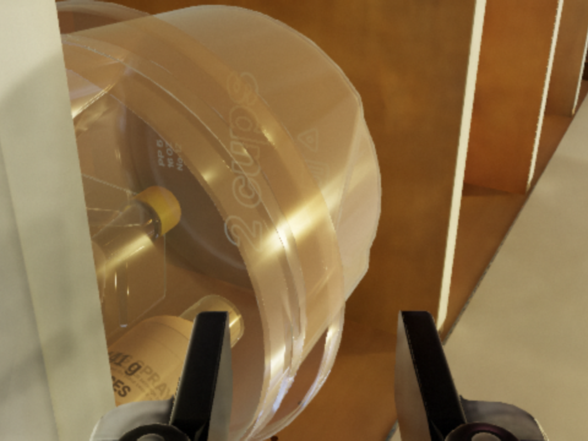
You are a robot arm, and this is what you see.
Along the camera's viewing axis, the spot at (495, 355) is 18.1 inches out.
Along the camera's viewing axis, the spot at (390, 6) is 15.7 inches out.
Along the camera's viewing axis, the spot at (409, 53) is 15.9 inches out.
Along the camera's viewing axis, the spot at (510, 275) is 21.4 inches out.
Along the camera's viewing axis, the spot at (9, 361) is 5.5 inches out.
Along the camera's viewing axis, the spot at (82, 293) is 6.0 inches out.
